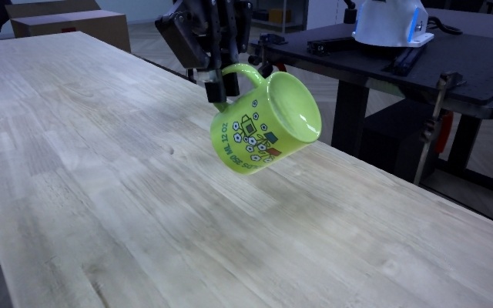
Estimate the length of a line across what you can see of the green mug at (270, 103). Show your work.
Physical size ≈ 12.1 cm
Endpoints: (210, 135), (305, 86)
Size in the image = sqrt((305 - 210)^2 + (135 - 86)^2) = 107 px
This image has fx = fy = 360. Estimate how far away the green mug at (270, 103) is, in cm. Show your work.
Distance = focal length * physical size / size in the image = 360 * 12.1 / 107 = 40.7 cm
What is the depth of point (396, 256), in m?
0.417
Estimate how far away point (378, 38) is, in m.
0.875
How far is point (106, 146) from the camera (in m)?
0.649
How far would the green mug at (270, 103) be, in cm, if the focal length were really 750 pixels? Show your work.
Distance = focal length * physical size / size in the image = 750 * 12.1 / 107 = 84.8 cm
